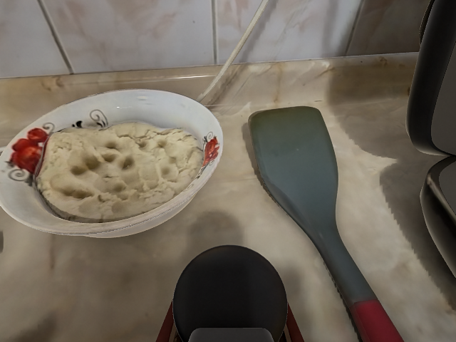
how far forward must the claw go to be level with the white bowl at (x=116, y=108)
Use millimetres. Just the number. 196
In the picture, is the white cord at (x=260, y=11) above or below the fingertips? Above
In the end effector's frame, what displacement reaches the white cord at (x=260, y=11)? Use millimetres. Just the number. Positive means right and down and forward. 30, -208, 140
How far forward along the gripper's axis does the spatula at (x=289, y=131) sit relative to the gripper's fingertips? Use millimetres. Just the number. 170
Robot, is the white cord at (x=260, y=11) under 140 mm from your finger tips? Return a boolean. False
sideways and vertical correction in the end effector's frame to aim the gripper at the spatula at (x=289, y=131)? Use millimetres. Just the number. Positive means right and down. 70, -94
